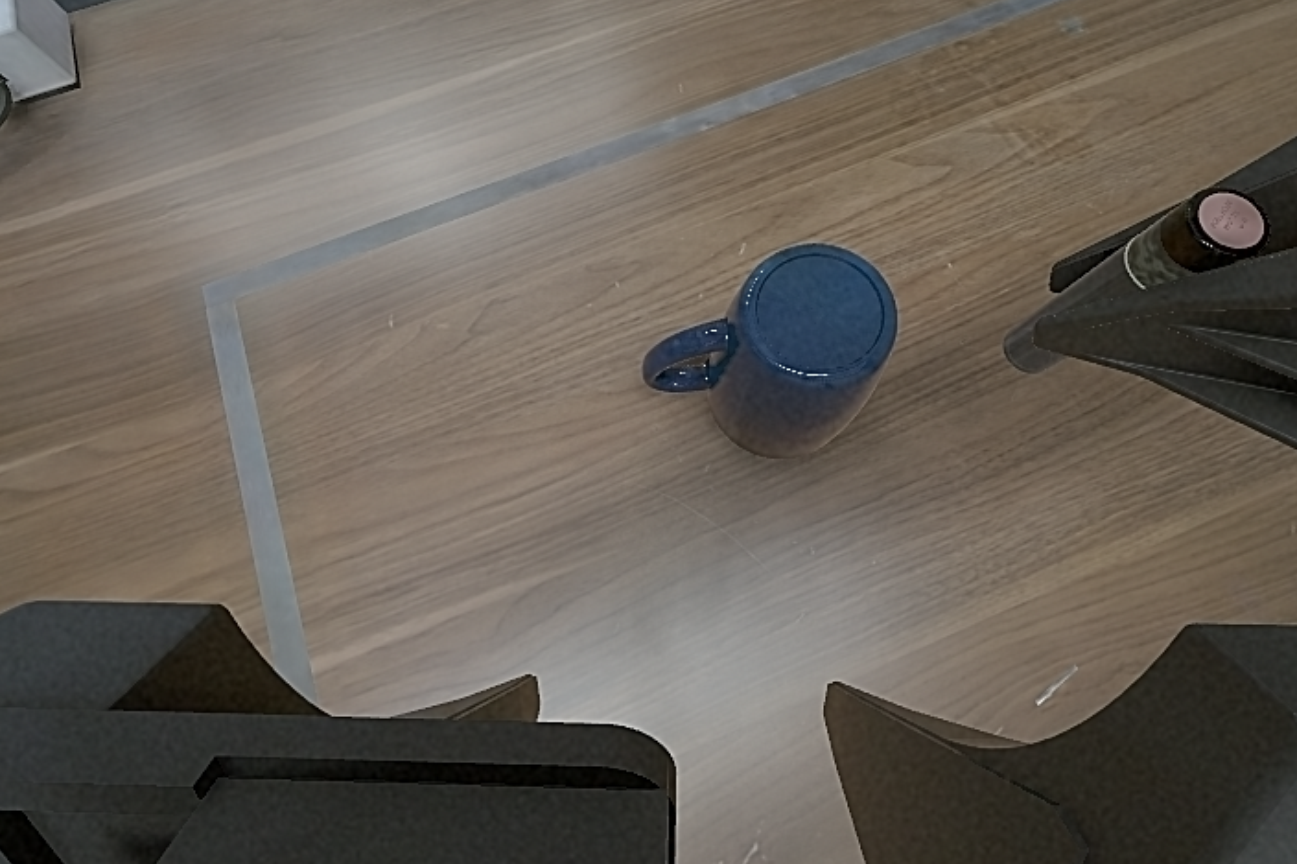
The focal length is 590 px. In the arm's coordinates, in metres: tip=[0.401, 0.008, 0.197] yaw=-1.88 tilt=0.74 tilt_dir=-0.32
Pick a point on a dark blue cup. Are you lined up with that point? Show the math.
Dark blue cup: pixel (796, 312)
Going straight down, the gripper lands at: (675, 640)
Gap right in the image ≈ 0.049 m
Gap up in the image ≈ 0.140 m
Image right, in the arm's axes = (cos(yaw), sin(yaw)) = (cos(-1.88), sin(-1.88)) = (-0.304, -0.953)
Image up, in the arm's axes = (-sin(yaw), cos(yaw)) = (0.953, -0.304)
Move = gap right * image right + gap up * image up = 0.049 * (-0.304, -0.953) + 0.140 * (0.953, -0.304) = (0.119, -0.089) m
Goal = tip + move = (0.401, 0.008) + (0.119, -0.089) = (0.520, -0.081) m
Length of the move = sqrt(0.119^2 + (-0.089)^2) = 0.149 m
Lined up (within 0.02 m)? 0.149 >= 0.02, so no
